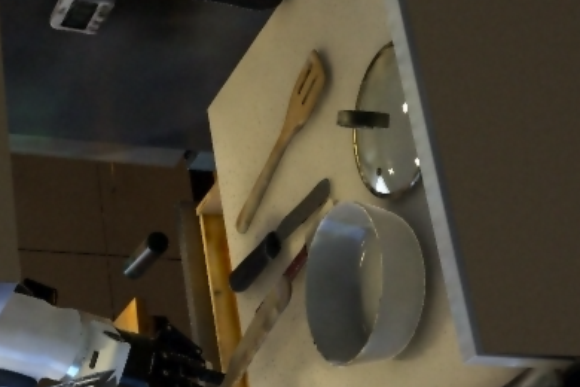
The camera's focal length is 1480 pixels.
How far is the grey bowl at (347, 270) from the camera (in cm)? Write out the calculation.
Actual size ≈ 16.7 cm
Edge pixels: (365, 204), (365, 364)
Size in pixels = 364 - 204 = 160 px
Distance = focal length * actual size / size in pixels = 1480 * 16.7 / 160 = 154.5 cm
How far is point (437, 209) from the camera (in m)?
1.33
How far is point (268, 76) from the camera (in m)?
1.93
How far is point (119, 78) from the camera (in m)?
2.02
